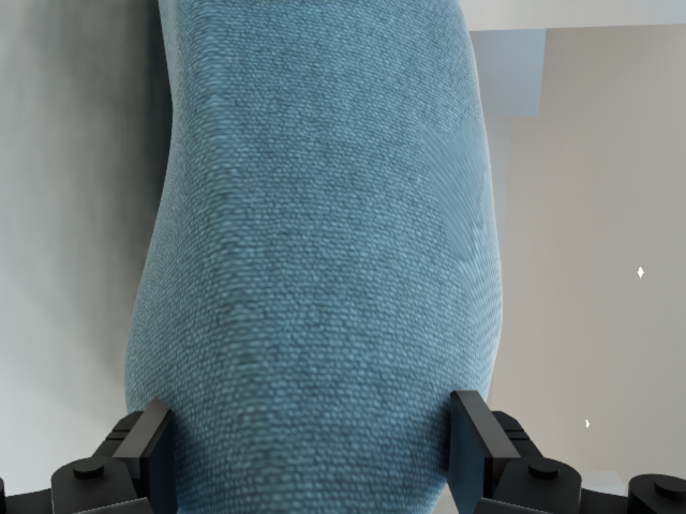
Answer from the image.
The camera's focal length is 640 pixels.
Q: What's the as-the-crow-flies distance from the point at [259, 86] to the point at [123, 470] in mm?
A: 94
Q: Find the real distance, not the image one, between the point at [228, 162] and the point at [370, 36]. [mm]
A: 64
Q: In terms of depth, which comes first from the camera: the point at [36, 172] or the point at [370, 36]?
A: point at [370, 36]
